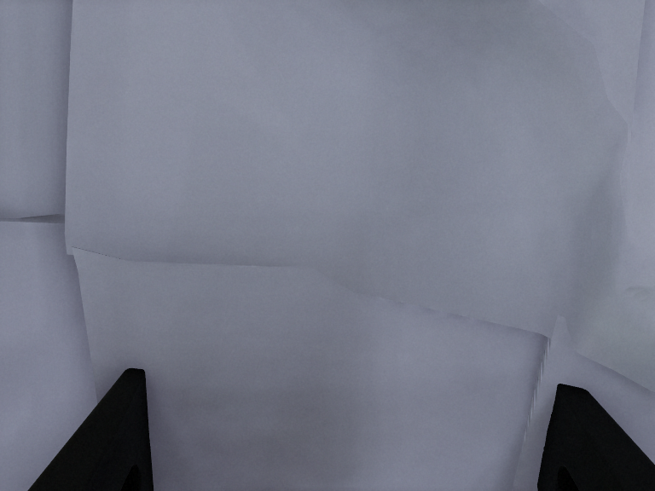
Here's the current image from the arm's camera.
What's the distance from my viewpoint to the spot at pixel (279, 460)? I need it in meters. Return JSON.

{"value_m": 0.104}

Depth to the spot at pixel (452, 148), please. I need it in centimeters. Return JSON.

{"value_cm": 8.9}

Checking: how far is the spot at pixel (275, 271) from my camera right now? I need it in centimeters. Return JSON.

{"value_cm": 9.6}

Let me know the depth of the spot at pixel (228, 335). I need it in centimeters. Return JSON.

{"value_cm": 9.8}

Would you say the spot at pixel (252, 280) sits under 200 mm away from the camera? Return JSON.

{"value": true}

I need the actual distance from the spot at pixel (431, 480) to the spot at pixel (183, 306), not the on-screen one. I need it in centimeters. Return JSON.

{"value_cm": 5.0}

